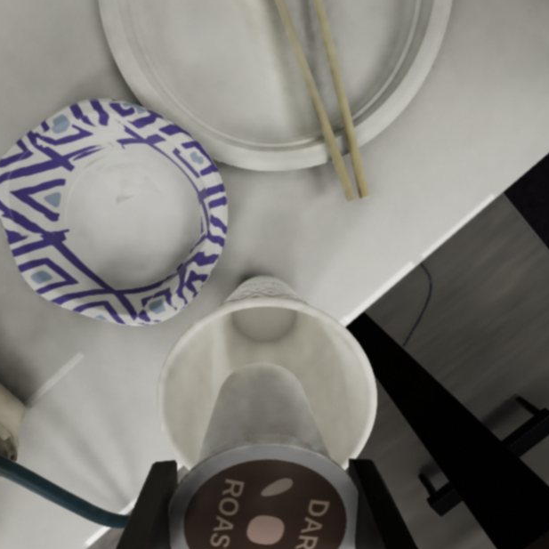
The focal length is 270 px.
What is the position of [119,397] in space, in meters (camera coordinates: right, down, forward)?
(-0.136, 0.103, 0.238)

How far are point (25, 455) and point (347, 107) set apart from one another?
1.288 feet

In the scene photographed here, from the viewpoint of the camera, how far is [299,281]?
222 mm

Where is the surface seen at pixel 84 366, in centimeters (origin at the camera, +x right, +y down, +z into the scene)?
(-16.4, 7.5, 22.9)

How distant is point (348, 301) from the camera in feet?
0.75

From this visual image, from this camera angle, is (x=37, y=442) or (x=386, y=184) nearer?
(x=386, y=184)

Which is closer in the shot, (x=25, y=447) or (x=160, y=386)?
(x=160, y=386)

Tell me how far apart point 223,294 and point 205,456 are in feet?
0.49

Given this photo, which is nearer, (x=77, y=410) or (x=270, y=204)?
(x=270, y=204)

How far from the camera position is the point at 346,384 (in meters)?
0.14

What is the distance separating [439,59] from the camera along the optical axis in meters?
0.19

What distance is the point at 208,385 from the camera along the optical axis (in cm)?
15.5

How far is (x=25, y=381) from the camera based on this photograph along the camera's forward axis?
0.23 metres

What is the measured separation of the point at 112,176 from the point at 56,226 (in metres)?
0.06

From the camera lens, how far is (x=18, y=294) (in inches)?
8.34

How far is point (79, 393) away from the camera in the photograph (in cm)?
23.5

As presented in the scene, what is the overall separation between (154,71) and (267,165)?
0.10m

